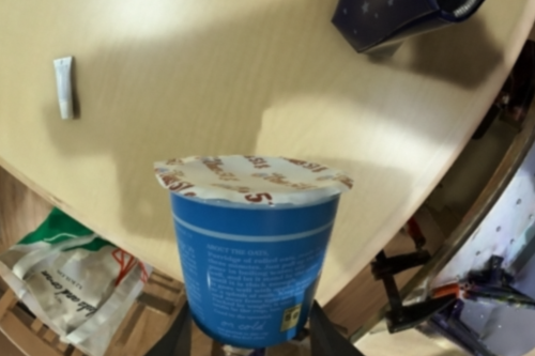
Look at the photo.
(1) left/right + up/down from the gripper axis to the white tube
Solution: left 0.199 metres, then up 0.172 metres
(2) The white tube: how far in front of the fingers, along the direction the hand points?
Solution: 0.138 metres
